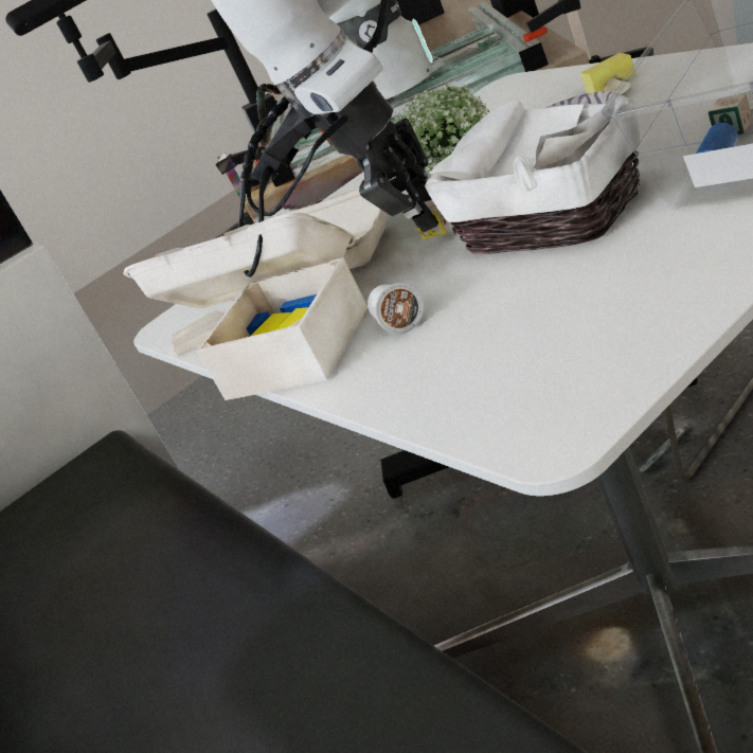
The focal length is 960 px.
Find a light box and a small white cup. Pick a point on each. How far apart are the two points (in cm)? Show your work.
Light box: at (252, 375), depth ~ 94.2 cm
Small white cup: at (384, 304), depth ~ 91.8 cm
Offset across the image ~ 14.6 cm
Depth offset = 94.2 - 91.8 = 2.4 cm
Straight-line distance = sqrt(offset across the image**2 + depth offset**2) = sqrt(14.6**2 + 2.4**2) = 14.8 cm
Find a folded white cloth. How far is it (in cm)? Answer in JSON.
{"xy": [483, 135], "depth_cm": 100.7}
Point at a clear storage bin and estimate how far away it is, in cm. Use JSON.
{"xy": [740, 129], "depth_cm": 81.5}
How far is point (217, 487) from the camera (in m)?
2.322
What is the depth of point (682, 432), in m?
1.772
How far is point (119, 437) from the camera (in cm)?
162.2
